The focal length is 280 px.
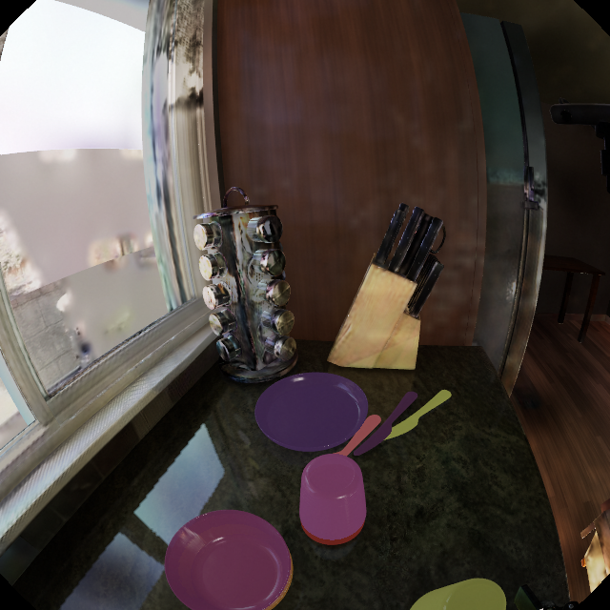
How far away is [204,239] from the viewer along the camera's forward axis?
0.442 metres

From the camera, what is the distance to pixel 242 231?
17.72 inches

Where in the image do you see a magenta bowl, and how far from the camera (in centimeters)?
[199,561], 19.1 centimeters

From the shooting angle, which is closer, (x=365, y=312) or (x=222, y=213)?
(x=222, y=213)

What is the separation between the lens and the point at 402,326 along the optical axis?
19.59 inches

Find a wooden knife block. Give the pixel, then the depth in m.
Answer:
(388,294), 0.481 m

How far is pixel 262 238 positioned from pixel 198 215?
0.120 metres

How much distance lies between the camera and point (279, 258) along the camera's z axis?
0.471 metres

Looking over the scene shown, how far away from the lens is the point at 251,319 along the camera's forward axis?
1.641 ft

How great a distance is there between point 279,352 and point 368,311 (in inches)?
7.09

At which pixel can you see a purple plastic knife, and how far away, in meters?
[366, 446], 0.360 meters

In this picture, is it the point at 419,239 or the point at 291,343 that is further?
the point at 291,343

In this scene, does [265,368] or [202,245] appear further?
[265,368]

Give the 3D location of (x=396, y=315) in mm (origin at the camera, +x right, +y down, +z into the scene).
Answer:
(166, 20, 491)

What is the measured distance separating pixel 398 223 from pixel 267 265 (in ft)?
0.775

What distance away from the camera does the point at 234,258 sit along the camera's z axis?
462 mm

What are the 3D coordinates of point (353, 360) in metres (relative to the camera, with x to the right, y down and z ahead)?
(0.097, 0.112, 0.551)

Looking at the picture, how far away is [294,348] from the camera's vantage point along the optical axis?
0.542 meters

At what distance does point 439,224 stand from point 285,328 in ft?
1.076

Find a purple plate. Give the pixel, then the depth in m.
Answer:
(316,421), 0.424 m

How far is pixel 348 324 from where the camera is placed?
0.524 metres
